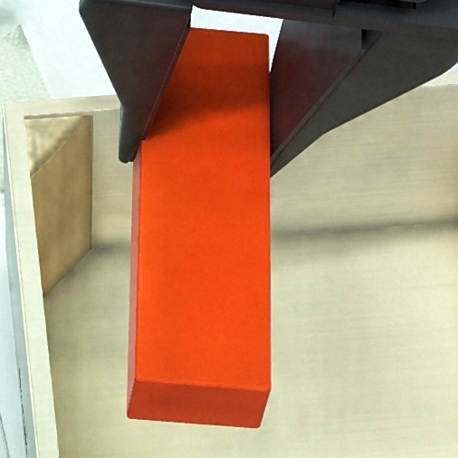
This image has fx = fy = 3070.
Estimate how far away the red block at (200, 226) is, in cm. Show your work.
Real span ~ 2.9 cm
Edges: (131, 225), (270, 228)
Apparent span = sqrt((270 - 131)**2 + (228 - 225)**2) = 139 px
Distance = focal length * real span / apparent span = 3070 * 2.9 / 139 = 64.1 cm
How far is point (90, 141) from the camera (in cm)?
70.9
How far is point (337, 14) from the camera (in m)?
0.58
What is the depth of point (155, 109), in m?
0.63
